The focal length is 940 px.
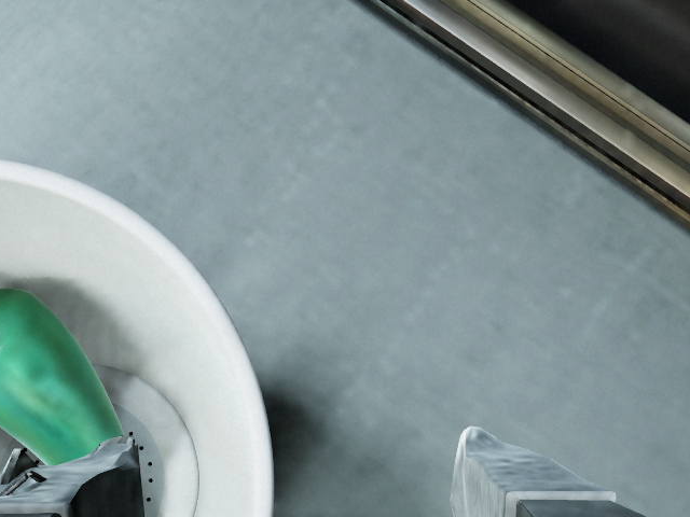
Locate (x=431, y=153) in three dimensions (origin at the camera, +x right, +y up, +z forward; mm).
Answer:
(27, 33, 297)

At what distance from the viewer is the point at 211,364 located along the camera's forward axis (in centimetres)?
24.0

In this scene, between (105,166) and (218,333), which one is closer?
(218,333)

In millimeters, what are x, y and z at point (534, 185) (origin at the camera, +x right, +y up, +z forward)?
(59, 23, 295)

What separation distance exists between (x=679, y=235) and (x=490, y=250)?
59 mm

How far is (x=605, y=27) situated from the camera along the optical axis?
30.0 centimetres

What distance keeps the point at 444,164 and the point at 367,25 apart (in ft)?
0.17

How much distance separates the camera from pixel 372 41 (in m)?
0.30

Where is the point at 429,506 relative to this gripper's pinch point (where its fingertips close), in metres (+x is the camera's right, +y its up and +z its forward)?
(0.031, -0.045, 0.139)

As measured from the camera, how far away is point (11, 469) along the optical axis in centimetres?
11.4

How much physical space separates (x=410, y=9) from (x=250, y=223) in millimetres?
82

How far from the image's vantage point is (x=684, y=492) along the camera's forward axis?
275 mm

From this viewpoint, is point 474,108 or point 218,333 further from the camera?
point 474,108

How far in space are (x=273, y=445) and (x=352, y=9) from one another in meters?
0.14

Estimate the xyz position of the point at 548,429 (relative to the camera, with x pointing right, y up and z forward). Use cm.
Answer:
(6.0, -5.1, 27.9)

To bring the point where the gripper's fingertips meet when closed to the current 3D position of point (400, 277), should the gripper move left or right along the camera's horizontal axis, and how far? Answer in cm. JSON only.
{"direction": "right", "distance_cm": 2.4}

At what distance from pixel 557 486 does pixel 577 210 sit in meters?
0.20

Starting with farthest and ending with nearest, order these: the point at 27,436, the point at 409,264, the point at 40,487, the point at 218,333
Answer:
the point at 409,264 → the point at 27,436 → the point at 218,333 → the point at 40,487

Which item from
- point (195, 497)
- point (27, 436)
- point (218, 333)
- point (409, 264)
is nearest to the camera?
point (218, 333)

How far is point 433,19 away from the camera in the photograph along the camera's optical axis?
0.29 meters

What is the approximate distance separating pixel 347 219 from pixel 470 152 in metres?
0.04

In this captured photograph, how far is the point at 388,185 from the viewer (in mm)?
295

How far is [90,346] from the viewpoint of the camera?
272 millimetres

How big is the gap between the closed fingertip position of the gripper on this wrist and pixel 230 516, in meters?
0.12

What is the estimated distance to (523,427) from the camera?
27.9 cm

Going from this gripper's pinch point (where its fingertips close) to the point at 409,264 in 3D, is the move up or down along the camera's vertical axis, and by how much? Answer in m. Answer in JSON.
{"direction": "up", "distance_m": 0.026}

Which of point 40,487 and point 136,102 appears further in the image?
point 136,102
